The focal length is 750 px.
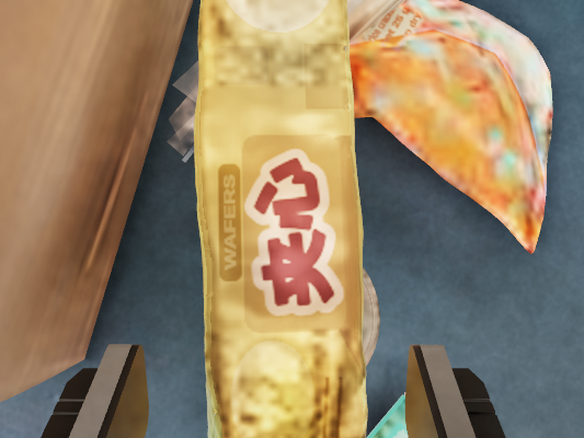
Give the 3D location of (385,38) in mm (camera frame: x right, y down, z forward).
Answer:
(34, -66, 275)

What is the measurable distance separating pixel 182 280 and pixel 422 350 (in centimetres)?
15.6

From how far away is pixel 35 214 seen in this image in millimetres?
200

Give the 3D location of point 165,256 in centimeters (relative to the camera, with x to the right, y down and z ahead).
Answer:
(-5.0, 1.5, 29.7)

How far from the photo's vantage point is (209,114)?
0.674 feet

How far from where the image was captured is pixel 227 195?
203mm

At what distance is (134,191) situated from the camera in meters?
0.30

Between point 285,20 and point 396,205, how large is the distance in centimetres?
11.2

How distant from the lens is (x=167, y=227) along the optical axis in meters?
0.30

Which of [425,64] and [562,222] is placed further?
[562,222]

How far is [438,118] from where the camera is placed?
264 mm

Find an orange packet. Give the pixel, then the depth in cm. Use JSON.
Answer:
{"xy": [496, 130], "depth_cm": 26.4}

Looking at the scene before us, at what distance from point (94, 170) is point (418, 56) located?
12.0cm

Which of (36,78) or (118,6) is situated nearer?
(36,78)

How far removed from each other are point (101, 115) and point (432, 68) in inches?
4.56

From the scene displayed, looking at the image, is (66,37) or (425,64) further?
(425,64)

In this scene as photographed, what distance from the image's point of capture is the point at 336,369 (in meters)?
0.20

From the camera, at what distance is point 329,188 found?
0.670 feet
